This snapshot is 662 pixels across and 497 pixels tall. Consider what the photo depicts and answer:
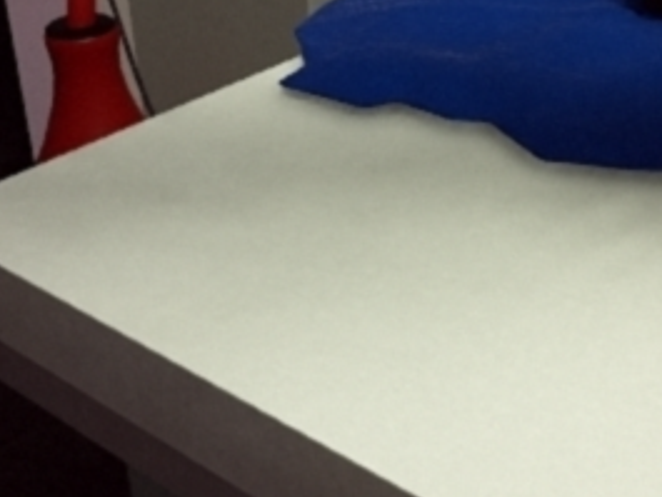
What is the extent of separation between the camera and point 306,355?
1.114 feet

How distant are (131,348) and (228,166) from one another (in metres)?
0.107

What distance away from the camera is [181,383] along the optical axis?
0.343 m

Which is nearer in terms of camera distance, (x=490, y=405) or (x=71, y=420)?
(x=490, y=405)

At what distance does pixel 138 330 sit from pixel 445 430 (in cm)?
9.5

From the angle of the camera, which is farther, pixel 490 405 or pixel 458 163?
pixel 458 163

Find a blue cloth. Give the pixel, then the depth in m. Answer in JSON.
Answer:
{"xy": [445, 23], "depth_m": 0.527}

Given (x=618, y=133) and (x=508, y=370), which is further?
(x=618, y=133)

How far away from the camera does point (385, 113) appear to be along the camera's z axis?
476 millimetres

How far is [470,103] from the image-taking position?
1.517 ft

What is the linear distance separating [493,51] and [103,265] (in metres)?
0.194

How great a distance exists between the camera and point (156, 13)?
185.3 centimetres

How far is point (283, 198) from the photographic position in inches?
16.52

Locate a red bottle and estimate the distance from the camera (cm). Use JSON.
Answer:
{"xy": [88, 41], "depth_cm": 158.9}

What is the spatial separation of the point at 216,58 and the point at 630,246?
146.4 cm

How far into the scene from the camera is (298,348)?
1.125 feet

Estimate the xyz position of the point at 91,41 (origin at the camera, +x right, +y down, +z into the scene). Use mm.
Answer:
(-300, -259, 1590)

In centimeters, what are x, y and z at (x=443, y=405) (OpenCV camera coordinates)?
(2.8, 3.9, 31.7)

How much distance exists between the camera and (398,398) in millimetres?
321
